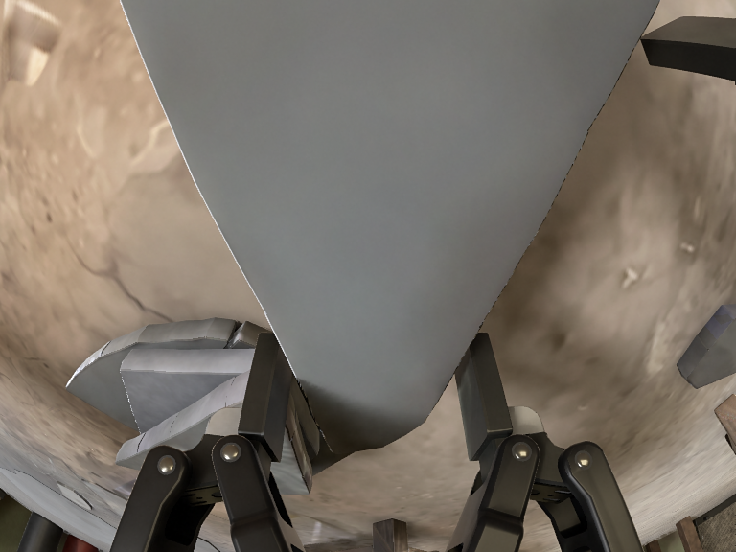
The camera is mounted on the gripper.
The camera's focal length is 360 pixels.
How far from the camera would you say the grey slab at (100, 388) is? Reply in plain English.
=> The distance between the lens and the grey slab at (100, 388) is 9.2 in.
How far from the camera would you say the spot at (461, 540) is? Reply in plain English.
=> The distance between the lens and the spot at (461, 540) is 2.8 in.
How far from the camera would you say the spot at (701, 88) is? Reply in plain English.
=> The distance between the lens and the spot at (701, 88) is 4.8 in.
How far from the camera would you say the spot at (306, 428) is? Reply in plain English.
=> The distance between the lens and the spot at (306, 428) is 8.5 in.
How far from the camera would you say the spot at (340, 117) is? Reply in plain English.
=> The distance between the lens and the spot at (340, 117) is 2.5 in.
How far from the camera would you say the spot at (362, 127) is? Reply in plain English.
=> The distance between the lens and the spot at (362, 127) is 2.6 in.
